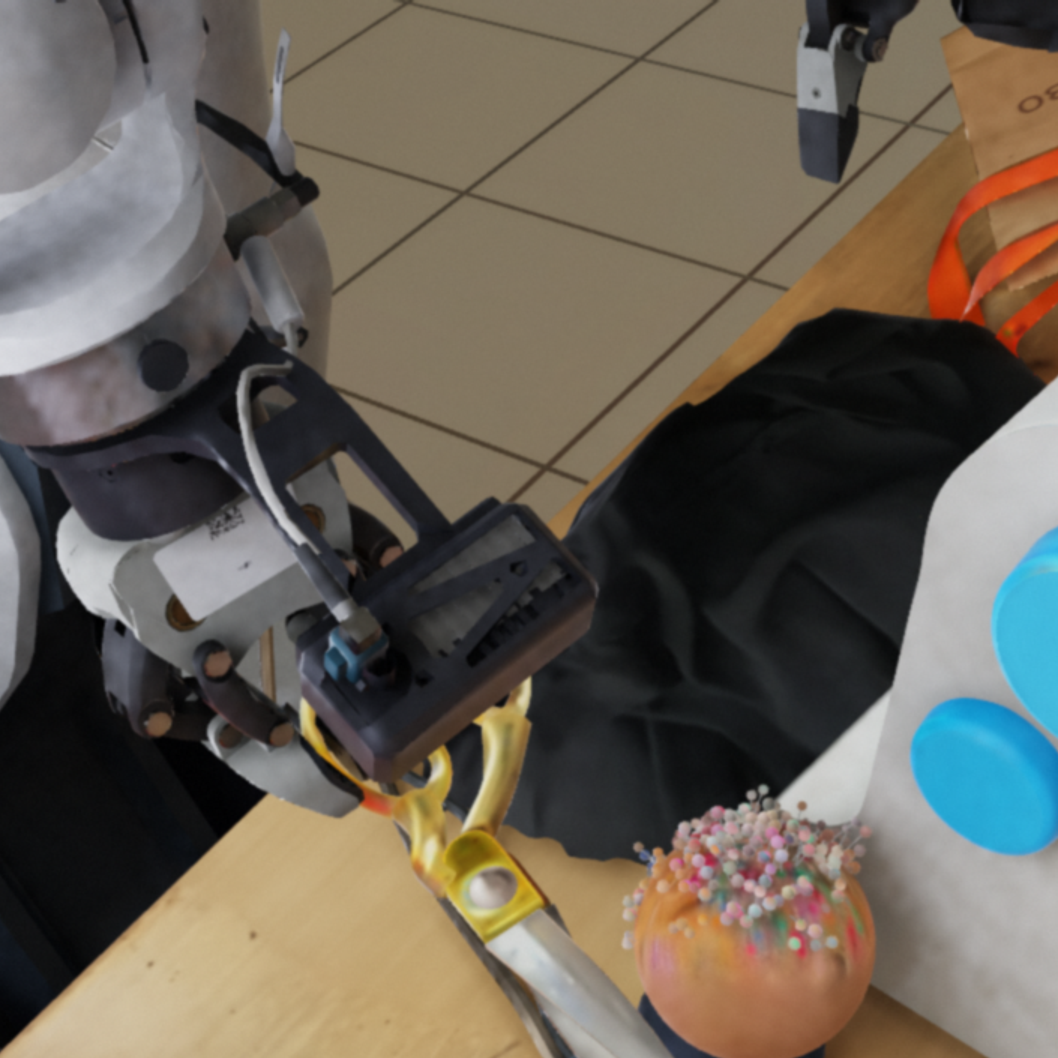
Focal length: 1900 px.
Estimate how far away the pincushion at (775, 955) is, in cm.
62.0
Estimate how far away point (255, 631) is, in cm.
52.1
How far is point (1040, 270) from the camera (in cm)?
91.5
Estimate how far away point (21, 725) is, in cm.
128.0
